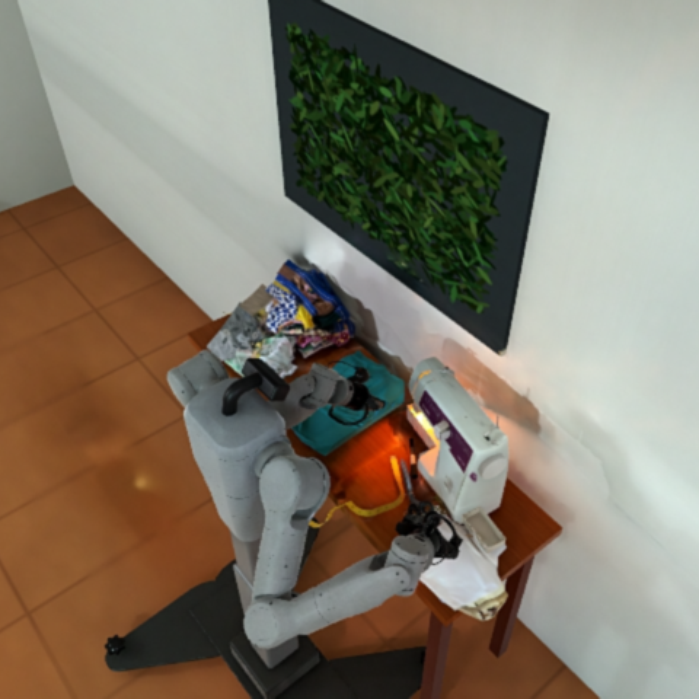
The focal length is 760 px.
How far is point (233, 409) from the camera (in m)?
1.654
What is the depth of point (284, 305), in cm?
251.2
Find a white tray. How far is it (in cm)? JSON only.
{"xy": [476, 519], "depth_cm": 202.7}
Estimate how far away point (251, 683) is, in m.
2.475
